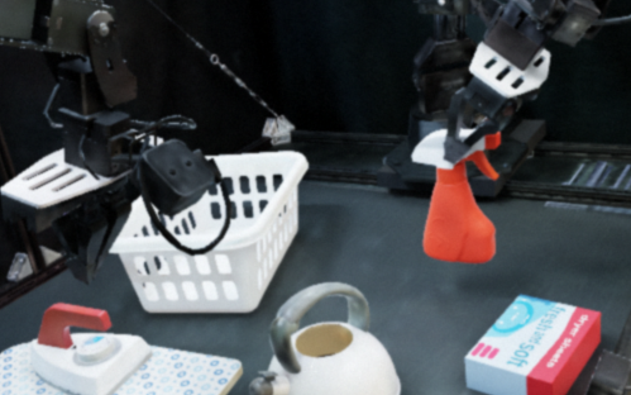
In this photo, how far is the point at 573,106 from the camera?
1.176 metres

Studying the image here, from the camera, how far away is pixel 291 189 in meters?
0.891

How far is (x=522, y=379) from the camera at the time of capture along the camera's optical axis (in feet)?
1.990

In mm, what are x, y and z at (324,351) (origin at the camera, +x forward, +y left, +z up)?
(706, -9, -153)

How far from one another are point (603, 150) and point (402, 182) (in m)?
0.320

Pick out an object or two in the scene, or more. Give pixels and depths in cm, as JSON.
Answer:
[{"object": "red handled toy iron", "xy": [89, 361], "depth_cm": 66.6}, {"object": "red spray bottle", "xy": [450, 209], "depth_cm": 74.2}]

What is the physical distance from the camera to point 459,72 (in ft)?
3.415

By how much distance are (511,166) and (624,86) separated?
0.809 ft

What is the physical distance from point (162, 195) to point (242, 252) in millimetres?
268

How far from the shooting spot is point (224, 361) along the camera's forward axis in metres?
0.679

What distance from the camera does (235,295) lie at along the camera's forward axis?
862 mm

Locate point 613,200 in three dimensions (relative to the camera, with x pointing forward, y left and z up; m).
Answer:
(0.956, -0.399, -0.004)

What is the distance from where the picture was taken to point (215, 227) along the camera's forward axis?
3.429ft

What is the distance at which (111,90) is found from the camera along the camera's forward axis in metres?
0.544

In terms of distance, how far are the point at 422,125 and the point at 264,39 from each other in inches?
17.56

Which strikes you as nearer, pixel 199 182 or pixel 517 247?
pixel 199 182

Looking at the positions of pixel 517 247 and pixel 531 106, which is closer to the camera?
pixel 517 247

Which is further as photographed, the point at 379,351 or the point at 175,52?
the point at 175,52
